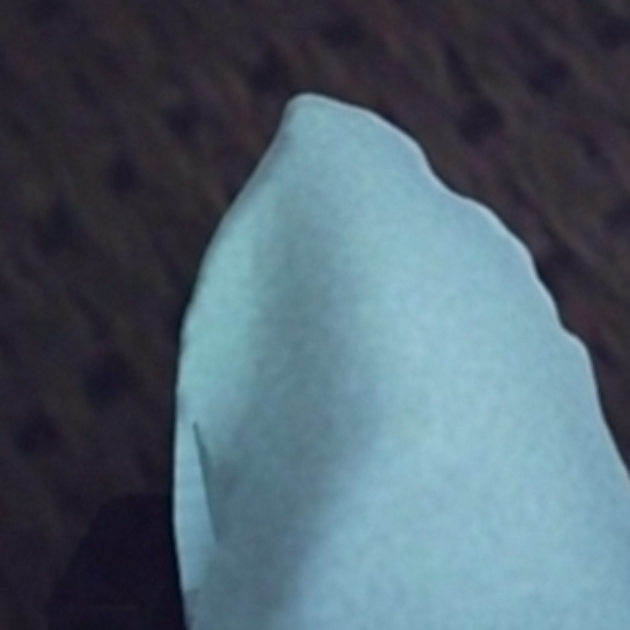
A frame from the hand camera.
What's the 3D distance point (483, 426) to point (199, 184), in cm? 8.9 centimetres.
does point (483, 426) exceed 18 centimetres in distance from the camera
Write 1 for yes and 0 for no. 0
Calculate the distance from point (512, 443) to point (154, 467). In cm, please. 7.9 centimetres.
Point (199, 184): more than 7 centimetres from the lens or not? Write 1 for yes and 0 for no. 1
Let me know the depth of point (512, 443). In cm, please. 7.4 centimetres.
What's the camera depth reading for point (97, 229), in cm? 15.4 centimetres.
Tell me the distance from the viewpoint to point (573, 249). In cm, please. 14.7 centimetres.
